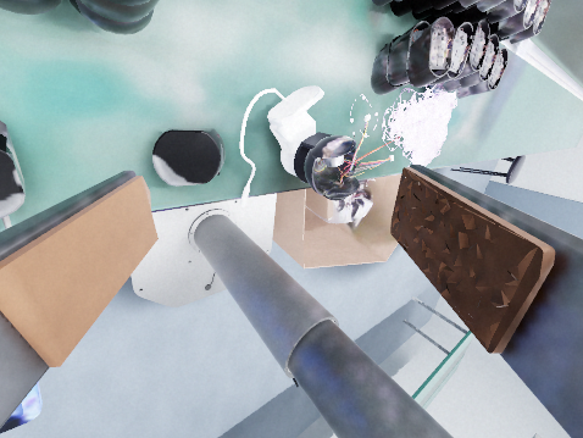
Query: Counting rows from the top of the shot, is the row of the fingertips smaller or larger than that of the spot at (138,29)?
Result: larger
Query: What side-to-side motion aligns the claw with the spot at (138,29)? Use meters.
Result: left 0.129 m
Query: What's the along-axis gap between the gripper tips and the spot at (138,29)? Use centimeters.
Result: 21.3 cm
